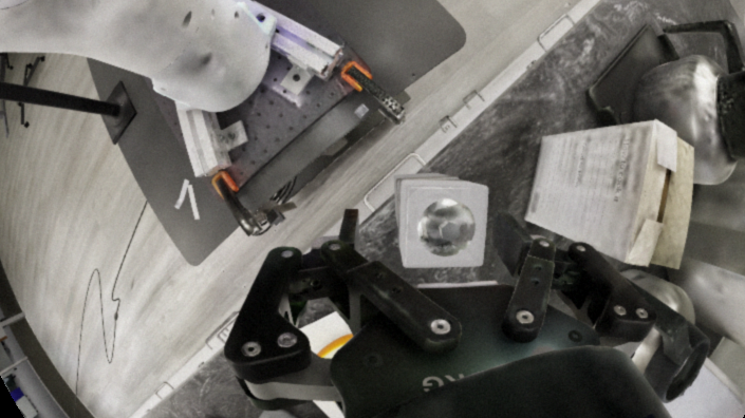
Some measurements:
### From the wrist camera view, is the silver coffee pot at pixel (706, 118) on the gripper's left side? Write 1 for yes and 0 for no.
0

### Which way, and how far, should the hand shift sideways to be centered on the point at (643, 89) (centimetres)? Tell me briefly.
31.0 centimetres right or so.

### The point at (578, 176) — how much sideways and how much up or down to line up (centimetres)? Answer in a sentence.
Go 14.4 centimetres right and 1.1 centimetres up.

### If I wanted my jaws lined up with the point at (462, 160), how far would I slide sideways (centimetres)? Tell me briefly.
Around 6.0 centimetres right.

